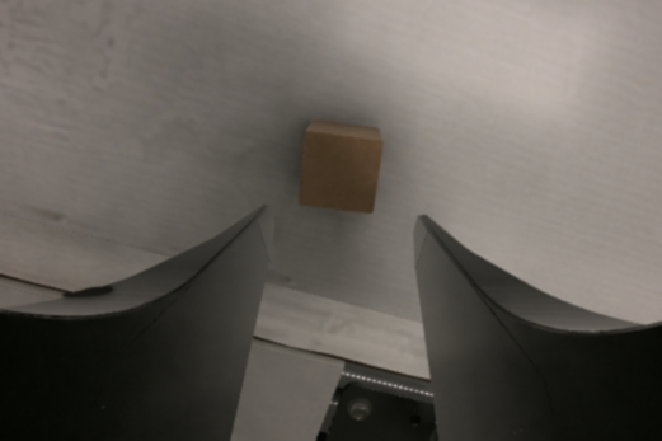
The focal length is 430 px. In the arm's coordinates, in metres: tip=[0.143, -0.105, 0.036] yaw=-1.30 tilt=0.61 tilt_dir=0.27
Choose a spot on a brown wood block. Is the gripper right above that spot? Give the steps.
Brown wood block: pixel (351, 170)
Where the gripper would land: (343, 182)
Error right in the image ≈ 0.003 m
Error up in the image ≈ 0.004 m
Image right, in the arm's axes = (cos(yaw), sin(yaw)) = (cos(-1.30), sin(-1.30)) = (0.267, -0.964)
Image up, in the arm's axes = (-sin(yaw), cos(yaw)) = (0.964, 0.267)
Move = error right × image right + error up × image up = 0.003 × (0.267, -0.964) + 0.004 × (0.964, 0.267) = (0.005, -0.002) m
New position = tip + move = (0.143, -0.105) + (0.005, -0.002) = (0.148, -0.107) m
Distance to move = √(0.005² + (-0.002)²) = 0.005 m
Lined up (within 0.02 m)? 0.005 < 0.02, so yes
